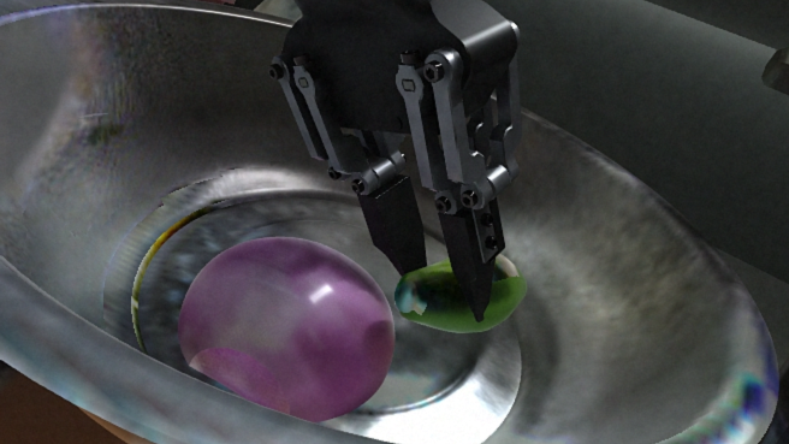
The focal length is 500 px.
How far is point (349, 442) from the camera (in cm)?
8.4
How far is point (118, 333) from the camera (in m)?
0.184
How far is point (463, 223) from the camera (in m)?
0.175
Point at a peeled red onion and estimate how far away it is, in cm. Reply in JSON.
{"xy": [327, 314], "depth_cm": 19.5}
